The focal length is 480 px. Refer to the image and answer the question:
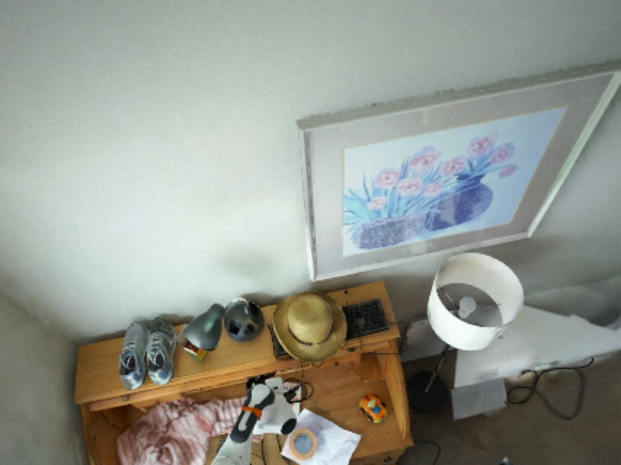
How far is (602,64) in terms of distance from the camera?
4.236 ft

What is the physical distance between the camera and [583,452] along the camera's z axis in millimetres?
2635

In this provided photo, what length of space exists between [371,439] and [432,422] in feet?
2.829

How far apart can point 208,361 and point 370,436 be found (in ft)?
2.553

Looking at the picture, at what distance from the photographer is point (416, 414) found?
2784 mm

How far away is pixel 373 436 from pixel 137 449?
1003 millimetres

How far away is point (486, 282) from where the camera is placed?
203.6 centimetres

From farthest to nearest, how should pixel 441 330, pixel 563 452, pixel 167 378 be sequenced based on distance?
pixel 563 452 > pixel 441 330 > pixel 167 378

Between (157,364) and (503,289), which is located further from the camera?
(503,289)

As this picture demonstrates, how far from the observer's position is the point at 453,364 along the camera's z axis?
294.0 centimetres

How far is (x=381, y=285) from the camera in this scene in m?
1.975

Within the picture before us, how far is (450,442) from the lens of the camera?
2.694 metres

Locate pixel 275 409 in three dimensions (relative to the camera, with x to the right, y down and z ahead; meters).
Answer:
(-0.126, 0.635, 1.715)

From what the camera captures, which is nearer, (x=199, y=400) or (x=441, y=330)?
(x=441, y=330)

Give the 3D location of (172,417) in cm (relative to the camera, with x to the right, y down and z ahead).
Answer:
(-60.7, 81.5, 207.9)

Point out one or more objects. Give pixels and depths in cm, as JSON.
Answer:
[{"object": "dark grey desk lamp", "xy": [250, 318], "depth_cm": 183.4}, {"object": "wooden furniture", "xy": [172, 391], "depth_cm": 183.2}, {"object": "straw hat", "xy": [322, 336], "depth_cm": 177.9}, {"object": "orange toy car", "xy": [374, 404], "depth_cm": 207.2}, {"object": "white floor lamp", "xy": [422, 384], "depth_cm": 285.5}]

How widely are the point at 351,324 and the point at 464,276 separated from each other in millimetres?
562

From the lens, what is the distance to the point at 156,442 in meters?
2.052
